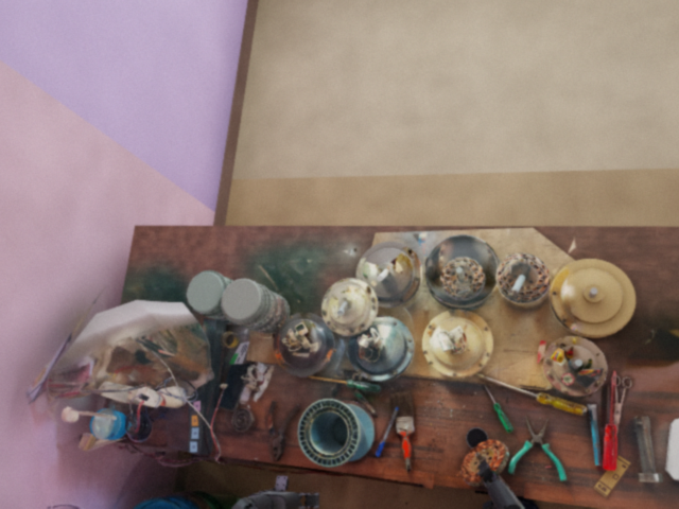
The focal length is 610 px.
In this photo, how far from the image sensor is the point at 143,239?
2031 mm

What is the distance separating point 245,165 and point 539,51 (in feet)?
4.609

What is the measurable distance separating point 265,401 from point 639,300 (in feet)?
3.395

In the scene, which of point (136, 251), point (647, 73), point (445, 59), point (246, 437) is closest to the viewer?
point (246, 437)

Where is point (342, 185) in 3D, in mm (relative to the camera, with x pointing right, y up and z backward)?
(11, 311, -2727)

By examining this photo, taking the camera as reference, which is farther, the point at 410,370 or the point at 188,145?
the point at 188,145

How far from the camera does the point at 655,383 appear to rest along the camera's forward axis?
4.903 ft

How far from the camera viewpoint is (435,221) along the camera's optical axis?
255.9 centimetres

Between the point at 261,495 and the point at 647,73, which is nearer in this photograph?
the point at 261,495

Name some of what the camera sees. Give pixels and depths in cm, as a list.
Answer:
- blue-grey fan motor (383,358): 161.1 cm
- cream fan motor (452,349): 156.1 cm
- pinkish-brown fan motor (570,376): 148.0 cm
- pale blue empty spool (351,427): 149.3 cm
- long yellow screwdriver (540,397): 153.4 cm

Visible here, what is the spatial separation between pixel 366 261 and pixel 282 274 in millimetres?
282

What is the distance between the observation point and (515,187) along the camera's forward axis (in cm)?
250.3

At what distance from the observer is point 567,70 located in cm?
257.6

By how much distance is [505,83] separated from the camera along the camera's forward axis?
263.8 centimetres

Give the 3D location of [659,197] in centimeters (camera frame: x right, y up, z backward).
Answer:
(120.6, 21.4, -233.7)

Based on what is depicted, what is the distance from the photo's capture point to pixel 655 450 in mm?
1457

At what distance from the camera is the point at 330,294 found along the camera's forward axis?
5.523 feet

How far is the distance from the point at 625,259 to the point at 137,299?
4.775ft
